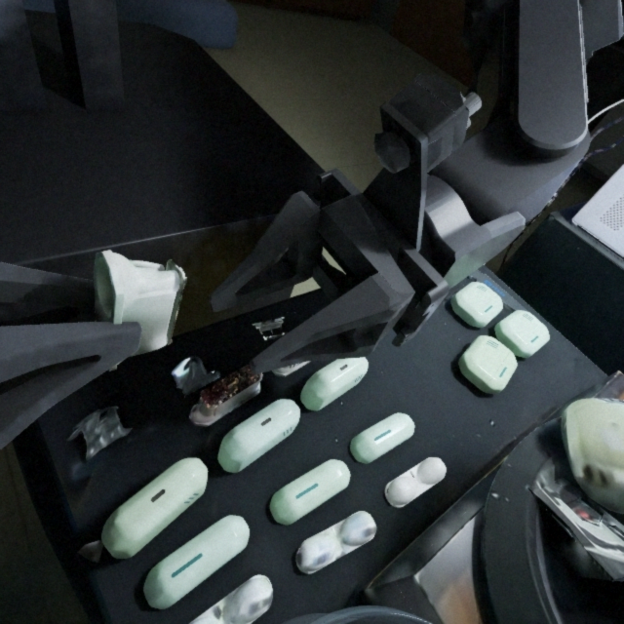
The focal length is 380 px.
1. Determine whether the pale green casing located at <172, 578> or the spot at pixel <369, 127> is closer to the camera.
pale green casing located at <172, 578>
2. Give me the depth of the pale green bottom shell located at <184, 477>. Use mm. Digits only.
208
3. Depth estimate for the white lid insert located at <427, 470>, please. Use mm. Digits only.
274
4. which is nearer, the spot at pixel <333, 56> or the spot at pixel <585, 166>
spot at pixel <585, 166>
